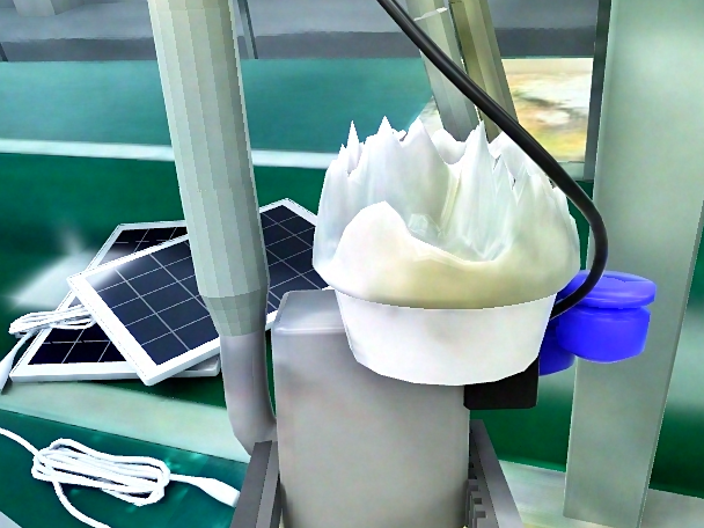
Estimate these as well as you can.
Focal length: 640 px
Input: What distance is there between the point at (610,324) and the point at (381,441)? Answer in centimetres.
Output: 5.5 cm
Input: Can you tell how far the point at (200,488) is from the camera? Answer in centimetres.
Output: 38.2 cm
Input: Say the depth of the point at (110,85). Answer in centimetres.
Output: 113.1 cm
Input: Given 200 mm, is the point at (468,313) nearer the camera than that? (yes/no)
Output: yes
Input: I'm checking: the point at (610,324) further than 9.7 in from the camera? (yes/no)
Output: no
